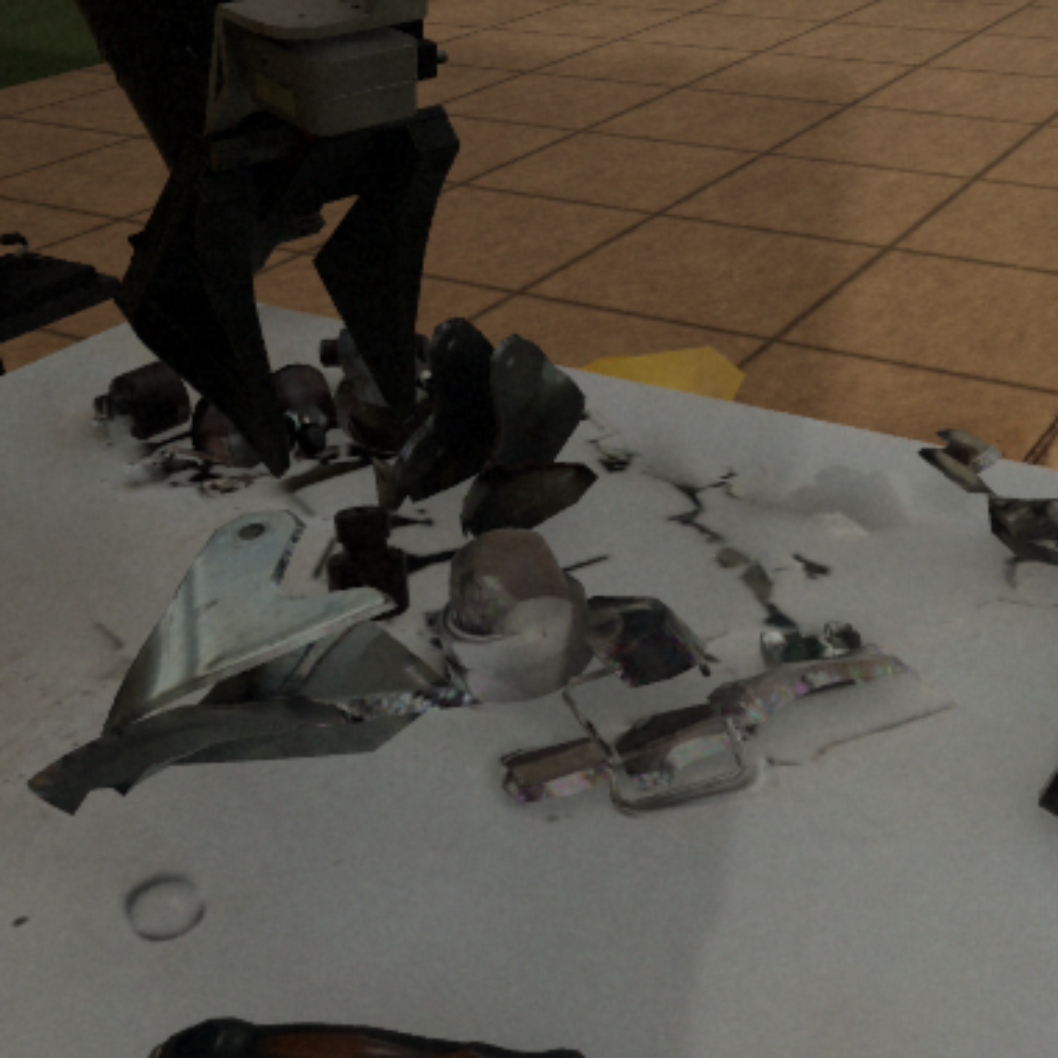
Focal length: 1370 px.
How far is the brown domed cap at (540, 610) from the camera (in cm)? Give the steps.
Real size: about 8.5 cm
Endpoints: (437, 624), (651, 597)
Apparent size = sqrt((651 - 437)^2 + (624 - 597)^2) = 216 px
Distance = focal length * real size / apparent size = 1370 * 8.5 / 216 = 53.9 cm
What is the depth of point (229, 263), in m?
0.467
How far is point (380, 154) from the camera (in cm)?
50.3
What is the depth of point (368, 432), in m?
0.710
